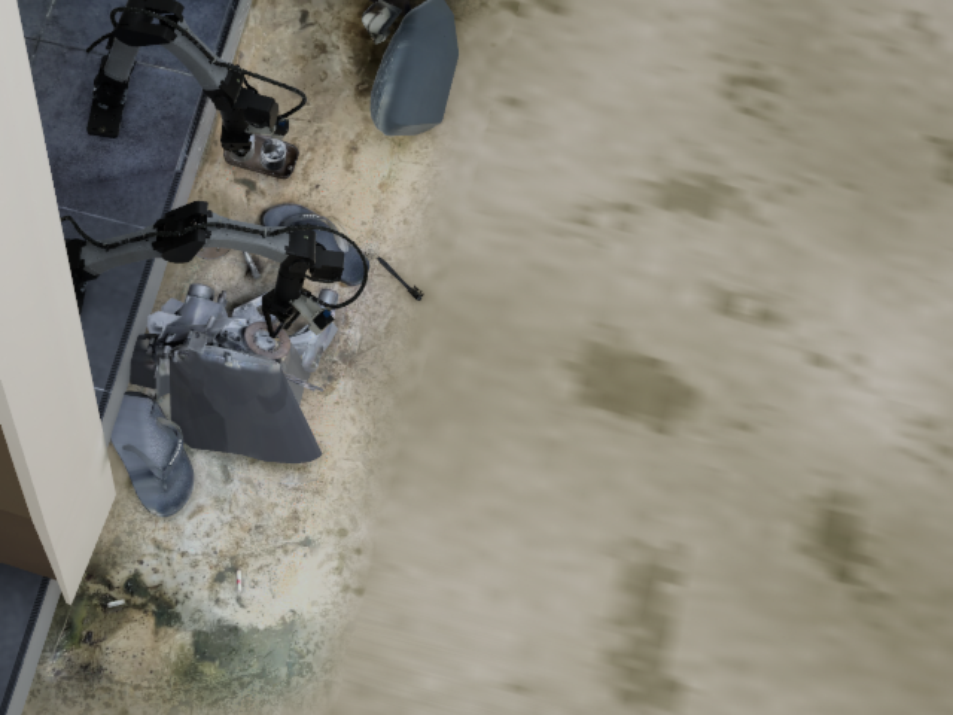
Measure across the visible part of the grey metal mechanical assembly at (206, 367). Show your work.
Physical span ≈ 42.1 cm
Edge pixels: (132, 354), (321, 388)
Apparent span = sqrt((321 - 132)^2 + (388 - 354)^2) = 192 px
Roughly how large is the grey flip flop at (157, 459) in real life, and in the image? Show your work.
Physical span ≈ 29.5 cm
Edge pixels: (125, 391), (181, 508)
Apparent span = sqrt((181 - 125)^2 + (508 - 391)^2) = 130 px
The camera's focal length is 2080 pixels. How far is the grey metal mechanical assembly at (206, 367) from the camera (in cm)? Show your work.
Distance = focal length * physical span / apparent span = 2080 * 42.1 / 192 = 456.1 cm
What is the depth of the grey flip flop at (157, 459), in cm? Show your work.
Distance = focal length * physical span / apparent span = 2080 * 29.5 / 130 = 472.0 cm
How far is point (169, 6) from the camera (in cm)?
426.0
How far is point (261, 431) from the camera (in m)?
4.42
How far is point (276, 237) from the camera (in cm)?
423.0
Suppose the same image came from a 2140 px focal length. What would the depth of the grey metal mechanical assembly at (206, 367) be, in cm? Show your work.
Distance = focal length * physical span / apparent span = 2140 * 42.1 / 192 = 469.2 cm
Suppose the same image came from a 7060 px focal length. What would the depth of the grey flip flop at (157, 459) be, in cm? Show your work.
Distance = focal length * physical span / apparent span = 7060 * 29.5 / 130 = 1602.1 cm
